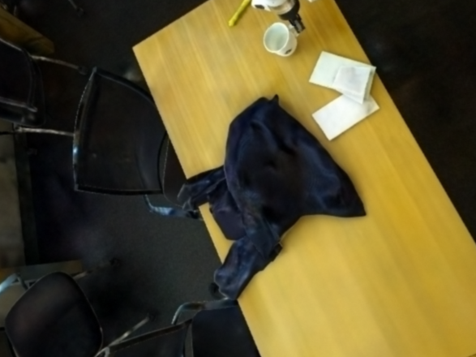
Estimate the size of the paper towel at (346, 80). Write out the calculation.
Real span: about 10.8 cm
Edge pixels: (335, 78), (366, 85)
Span in the image = sqrt((366 - 335)^2 + (85 - 78)^2) = 32 px
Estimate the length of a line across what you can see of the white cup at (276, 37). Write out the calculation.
Real span: about 11.1 cm
Edge pixels: (264, 36), (296, 41)
Span in the image = sqrt((296 - 264)^2 + (41 - 36)^2) = 32 px
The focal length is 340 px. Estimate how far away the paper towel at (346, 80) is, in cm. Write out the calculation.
Depth = focal length * real span / span in the image = 340 * 10.8 / 32 = 114.8 cm
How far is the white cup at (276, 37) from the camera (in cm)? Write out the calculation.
Depth = focal length * real span / span in the image = 340 * 11.1 / 32 = 117.9 cm
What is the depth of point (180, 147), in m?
1.30
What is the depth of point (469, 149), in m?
1.73
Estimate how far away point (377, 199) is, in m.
1.11
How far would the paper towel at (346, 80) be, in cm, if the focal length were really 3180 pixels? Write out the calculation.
Depth = focal length * real span / span in the image = 3180 * 10.8 / 32 = 1073.2 cm
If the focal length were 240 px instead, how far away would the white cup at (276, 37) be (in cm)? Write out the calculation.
Depth = focal length * real span / span in the image = 240 * 11.1 / 32 = 83.2 cm
